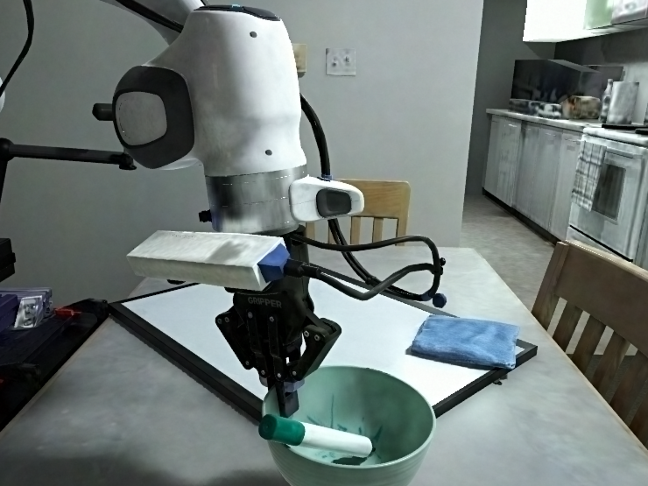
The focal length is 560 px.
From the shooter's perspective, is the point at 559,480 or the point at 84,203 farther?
the point at 84,203

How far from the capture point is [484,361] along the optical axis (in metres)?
0.791

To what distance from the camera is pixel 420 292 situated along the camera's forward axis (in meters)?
1.119

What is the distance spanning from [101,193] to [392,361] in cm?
178.8

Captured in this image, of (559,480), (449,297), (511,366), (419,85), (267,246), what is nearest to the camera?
(267,246)

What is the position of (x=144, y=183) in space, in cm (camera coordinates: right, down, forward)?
(-71.7, -23.8, 223.9)

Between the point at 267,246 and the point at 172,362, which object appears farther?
the point at 172,362

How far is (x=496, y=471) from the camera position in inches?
23.99

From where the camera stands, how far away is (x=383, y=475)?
0.423m

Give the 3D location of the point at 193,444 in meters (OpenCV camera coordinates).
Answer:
(-0.150, 0.230, 0.640)

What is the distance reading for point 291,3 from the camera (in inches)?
80.72

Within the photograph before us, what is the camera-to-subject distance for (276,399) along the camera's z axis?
1.688 ft

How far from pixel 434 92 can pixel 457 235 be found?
1.897 feet

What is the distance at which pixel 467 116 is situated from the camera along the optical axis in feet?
7.094

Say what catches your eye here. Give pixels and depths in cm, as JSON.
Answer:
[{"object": "blue cloth", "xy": [472, 334], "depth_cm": 85.7}, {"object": "chair", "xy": [626, 300], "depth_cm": 88.0}, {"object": "marker", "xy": [346, 443], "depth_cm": 48.0}]

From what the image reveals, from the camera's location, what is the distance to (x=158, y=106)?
449 mm

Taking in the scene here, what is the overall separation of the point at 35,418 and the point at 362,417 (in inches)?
16.21

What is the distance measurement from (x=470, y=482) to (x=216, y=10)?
51.6 centimetres
